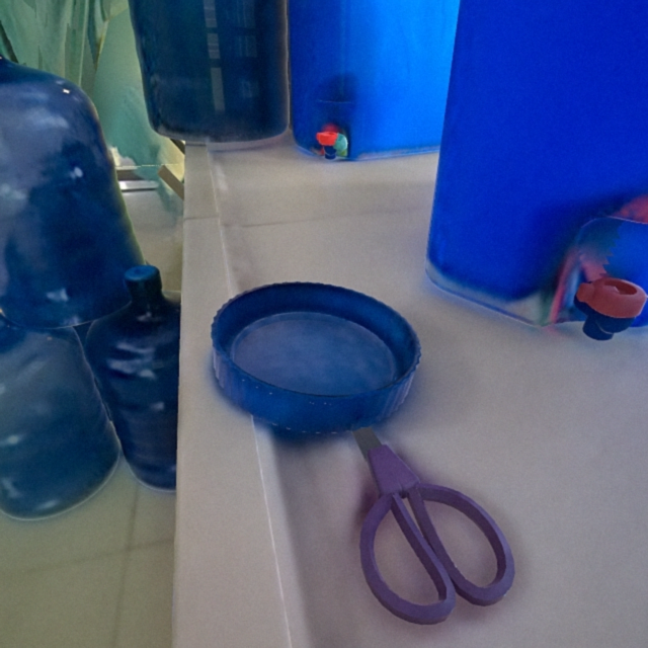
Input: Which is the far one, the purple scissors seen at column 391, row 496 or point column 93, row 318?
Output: point column 93, row 318
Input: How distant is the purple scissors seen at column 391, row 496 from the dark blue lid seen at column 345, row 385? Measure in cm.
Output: 7.2 centimetres
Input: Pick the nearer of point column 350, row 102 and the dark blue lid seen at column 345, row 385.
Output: the dark blue lid seen at column 345, row 385
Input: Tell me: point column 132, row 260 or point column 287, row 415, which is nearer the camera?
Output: point column 287, row 415
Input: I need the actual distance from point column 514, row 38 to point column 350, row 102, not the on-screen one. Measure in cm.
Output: 46.3 centimetres
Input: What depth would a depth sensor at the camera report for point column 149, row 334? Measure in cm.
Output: 76.2 centimetres
